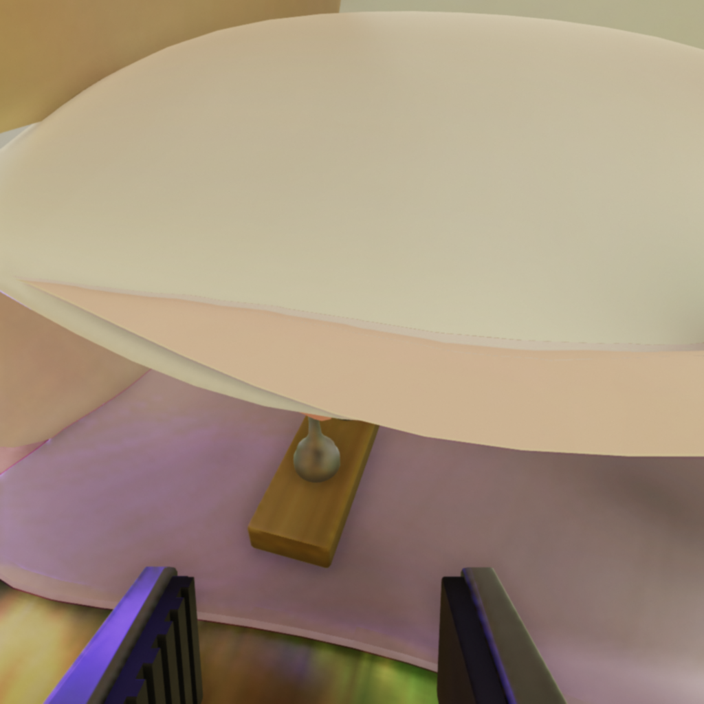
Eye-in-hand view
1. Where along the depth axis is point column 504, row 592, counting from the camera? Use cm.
6.6
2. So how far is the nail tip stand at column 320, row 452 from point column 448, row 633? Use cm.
5.0
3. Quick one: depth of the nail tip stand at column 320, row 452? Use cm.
11.0
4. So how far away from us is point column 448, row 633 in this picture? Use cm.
6.5
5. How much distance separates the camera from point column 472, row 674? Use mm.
54
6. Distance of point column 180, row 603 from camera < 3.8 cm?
No
